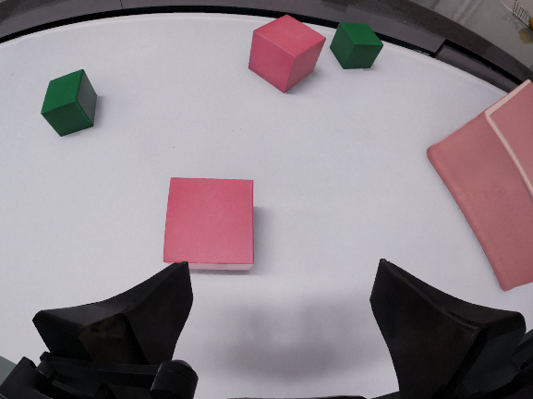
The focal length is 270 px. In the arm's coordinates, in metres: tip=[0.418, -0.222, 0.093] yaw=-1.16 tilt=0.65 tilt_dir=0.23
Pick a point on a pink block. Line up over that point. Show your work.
Pink block: at (273, 60)
Going straight down, the gripper lands at: (259, 282)
Gap right in the image: about 0.001 m
Gap up in the image: about 0.222 m
Image right, in the arm's axes = (cos(yaw), sin(yaw)) = (cos(-1.16), sin(-1.16)) = (0.399, -0.917)
Image up, in the arm's axes = (-sin(yaw), cos(yaw)) = (0.917, 0.399)
Move = gap right * image right + gap up * image up = 0.001 * (0.399, -0.917) + 0.222 * (0.917, 0.399) = (0.204, 0.088) m
Goal = tip + move = (0.418, -0.222) + (0.204, 0.088) = (0.622, -0.134) m
Length of the move = sqrt(0.204^2 + 0.088^2) = 0.222 m
Lined up already (within 0.02 m)? 0.222 >= 0.02, so no
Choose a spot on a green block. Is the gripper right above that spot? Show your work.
Green block: at (348, 38)
Going straight down, the gripper lands at: (259, 282)
Gap right in the image: about 0.094 m
Gap up in the image: about 0.286 m
Image right, in the arm's axes = (cos(yaw), sin(yaw)) = (cos(-1.16), sin(-1.16)) = (0.399, -0.917)
Image up, in the arm's axes = (-sin(yaw), cos(yaw)) = (0.917, 0.399)
Move = gap right * image right + gap up * image up = 0.094 * (0.399, -0.917) + 0.286 * (0.917, 0.399) = (0.300, 0.028) m
Goal = tip + move = (0.418, -0.222) + (0.300, 0.028) = (0.718, -0.194) m
Length of the move = sqrt(0.300^2 + 0.028^2) = 0.301 m
Lined up (within 0.02 m)? 0.301 >= 0.02, so no
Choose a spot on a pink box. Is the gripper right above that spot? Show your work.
Pink box: at (531, 223)
Going straight down, the gripper lands at: (259, 282)
Gap right in the image: about 0.283 m
Gap up in the image: about 0.037 m
Image right, in the arm's axes = (cos(yaw), sin(yaw)) = (cos(-1.16), sin(-1.16)) = (0.399, -0.917)
Image up, in the arm's axes = (-sin(yaw), cos(yaw)) = (0.917, 0.399)
Move = gap right * image right + gap up * image up = 0.283 * (0.399, -0.917) + 0.037 * (0.917, 0.399) = (0.147, -0.245) m
Goal = tip + move = (0.418, -0.222) + (0.147, -0.245) = (0.565, -0.467) m
Length of the move = sqrt(0.147^2 + (-0.245)^2) = 0.286 m
Lined up (within 0.02 m)? 0.286 >= 0.02, so no
